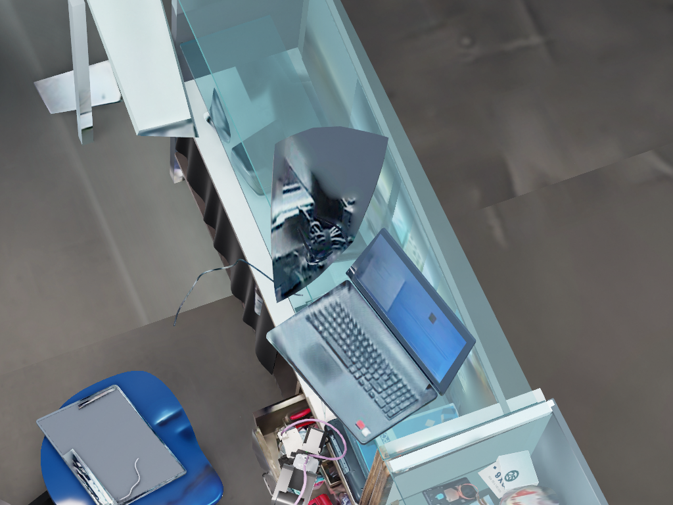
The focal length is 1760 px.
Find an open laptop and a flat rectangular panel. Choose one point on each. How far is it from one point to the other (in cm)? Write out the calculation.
Open laptop: at (357, 355), depth: about 447.5 cm
Flat rectangular panel: at (104, 454), depth: about 489.8 cm
Difference across the image: about 76.0 cm
Depth difference = 489.8 - 447.5 = 42.3 cm
Total distance = sqrt(difference across the image^2 + depth difference^2) = sqrt(76.0^2 + 42.3^2) = 87.0 cm
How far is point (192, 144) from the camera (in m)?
5.376
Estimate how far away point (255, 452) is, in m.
5.059
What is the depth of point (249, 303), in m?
5.237
